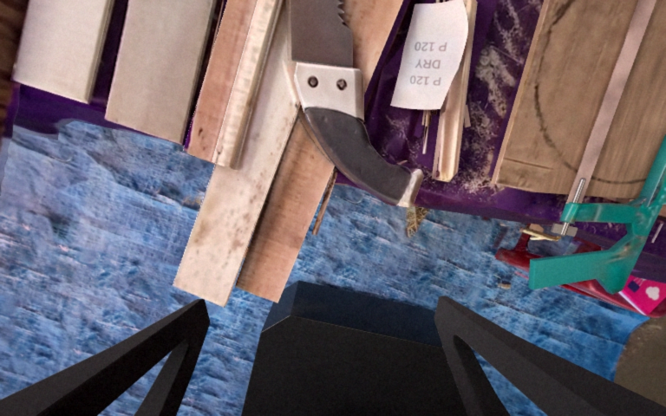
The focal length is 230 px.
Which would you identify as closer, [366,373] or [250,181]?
[250,181]

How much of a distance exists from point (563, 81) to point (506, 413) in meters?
0.27

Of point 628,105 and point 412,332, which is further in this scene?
point 412,332

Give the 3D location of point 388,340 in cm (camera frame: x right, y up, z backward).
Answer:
(14.4, -34.2, -60.3)

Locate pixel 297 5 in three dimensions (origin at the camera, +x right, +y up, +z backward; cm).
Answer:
(-3.2, 18.2, -21.0)

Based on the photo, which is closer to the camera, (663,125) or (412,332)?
(663,125)

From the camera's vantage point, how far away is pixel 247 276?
0.826 ft

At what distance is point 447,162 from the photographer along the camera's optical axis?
253 millimetres

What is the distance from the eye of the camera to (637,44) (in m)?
0.20

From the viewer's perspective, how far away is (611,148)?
21.9 cm

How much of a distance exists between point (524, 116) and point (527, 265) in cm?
72.9

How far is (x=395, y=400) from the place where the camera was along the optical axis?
0.62m

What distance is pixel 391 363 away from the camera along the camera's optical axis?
61.1 centimetres

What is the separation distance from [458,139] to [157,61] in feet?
1.00

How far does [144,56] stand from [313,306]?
612 millimetres

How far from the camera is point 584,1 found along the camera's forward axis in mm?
198

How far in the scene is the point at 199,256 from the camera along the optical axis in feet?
0.78
